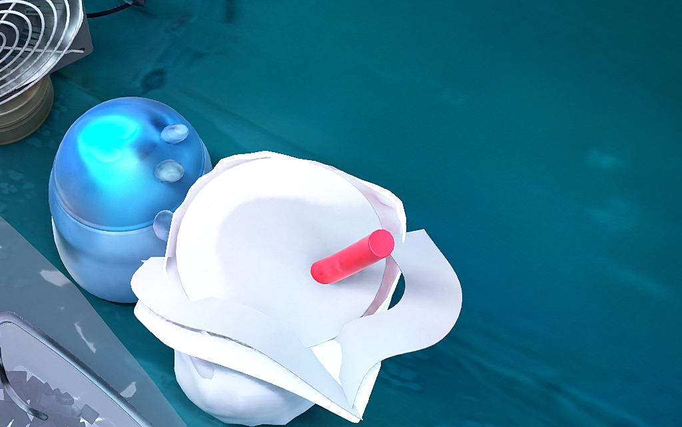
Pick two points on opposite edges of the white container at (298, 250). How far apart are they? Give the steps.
Actual size: about 9.6 cm
Opposite edges: (188, 206), (381, 283)
Size in pixels = sqrt((381 - 188)^2 + (283 - 206)^2) = 208 px
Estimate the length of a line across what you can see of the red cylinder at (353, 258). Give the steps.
Actual size: about 1.1 cm
Opposite edges: (347, 246), (360, 270)
Size in pixels = sqrt((360 - 347)^2 + (270 - 246)^2) = 27 px
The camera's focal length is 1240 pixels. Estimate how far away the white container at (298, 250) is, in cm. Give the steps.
Distance = focal length * actual size / size in pixels = 1240 * 9.6 / 208 = 57.2 cm
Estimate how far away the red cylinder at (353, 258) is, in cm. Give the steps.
Distance = focal length * actual size / size in pixels = 1240 * 1.1 / 27 = 50.5 cm
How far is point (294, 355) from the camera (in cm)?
54.4
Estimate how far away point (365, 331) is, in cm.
54.8
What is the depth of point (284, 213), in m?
0.573
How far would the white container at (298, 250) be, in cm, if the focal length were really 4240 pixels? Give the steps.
Distance = focal length * actual size / size in pixels = 4240 * 9.6 / 208 = 195.7 cm
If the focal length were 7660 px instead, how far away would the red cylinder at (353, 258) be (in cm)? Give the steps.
Distance = focal length * actual size / size in pixels = 7660 * 1.1 / 27 = 312.1 cm
